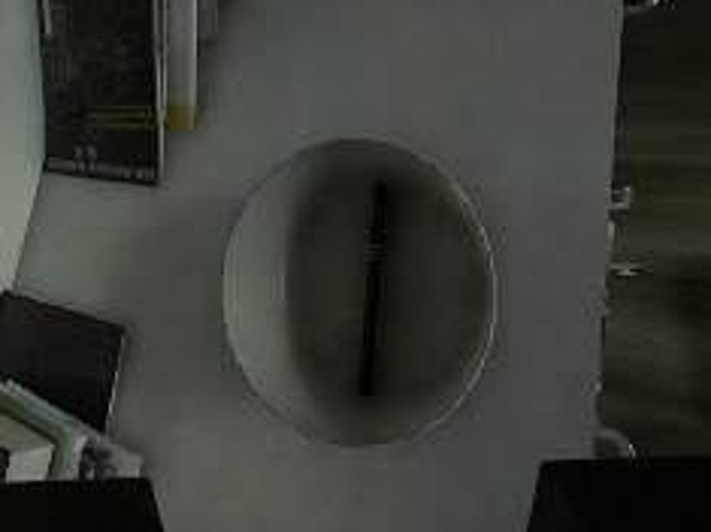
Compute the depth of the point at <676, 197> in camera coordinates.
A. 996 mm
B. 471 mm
A. 996 mm
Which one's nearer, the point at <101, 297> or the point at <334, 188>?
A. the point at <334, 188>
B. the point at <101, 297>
A. the point at <334, 188>
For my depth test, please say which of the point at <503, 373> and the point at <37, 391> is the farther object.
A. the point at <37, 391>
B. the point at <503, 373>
A. the point at <37, 391>
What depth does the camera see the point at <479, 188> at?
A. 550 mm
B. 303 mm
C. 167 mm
B. 303 mm
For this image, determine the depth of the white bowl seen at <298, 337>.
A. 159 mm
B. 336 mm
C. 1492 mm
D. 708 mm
B. 336 mm
